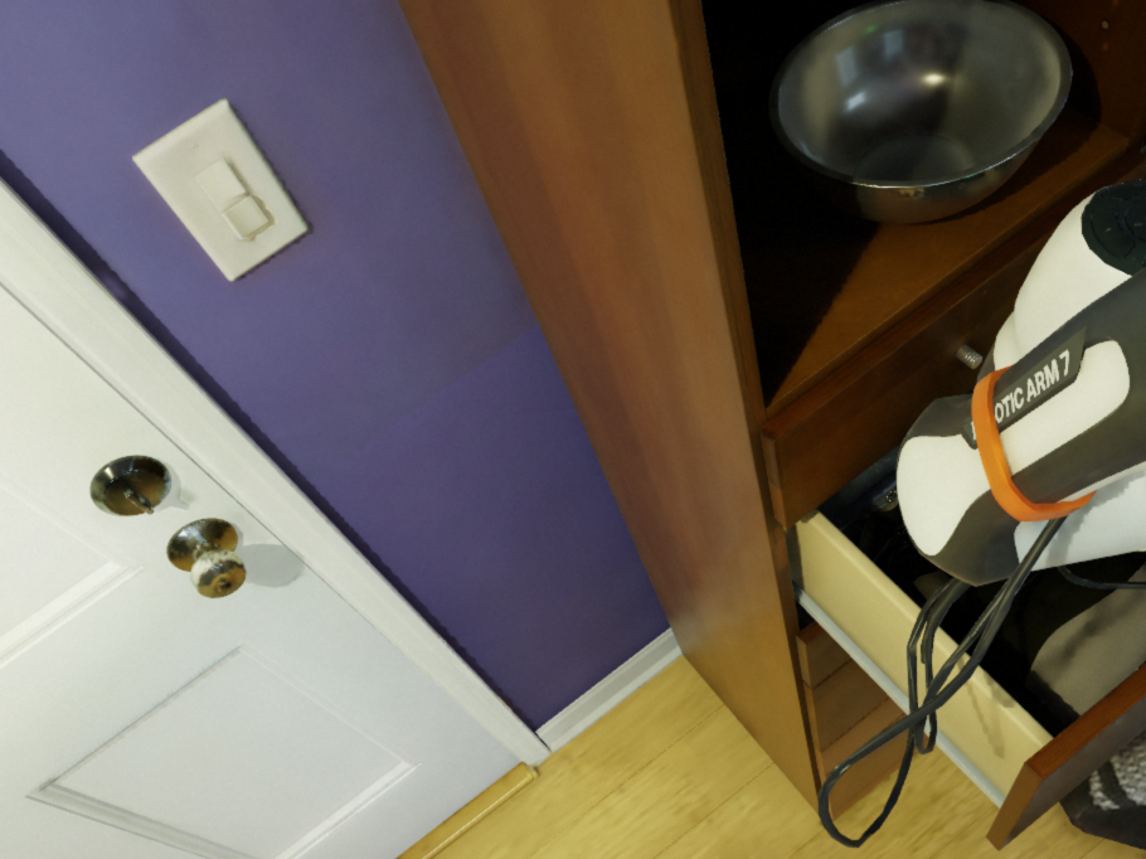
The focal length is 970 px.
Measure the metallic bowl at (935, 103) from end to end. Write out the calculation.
Actual size ≈ 19.5 cm
Edges: (804, 177), (1042, 18)
Size in the image = √((1042 − 804)² + (177 − 18)²) = 286 px
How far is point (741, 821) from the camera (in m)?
1.63
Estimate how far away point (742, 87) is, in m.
0.81
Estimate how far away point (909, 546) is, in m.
0.91
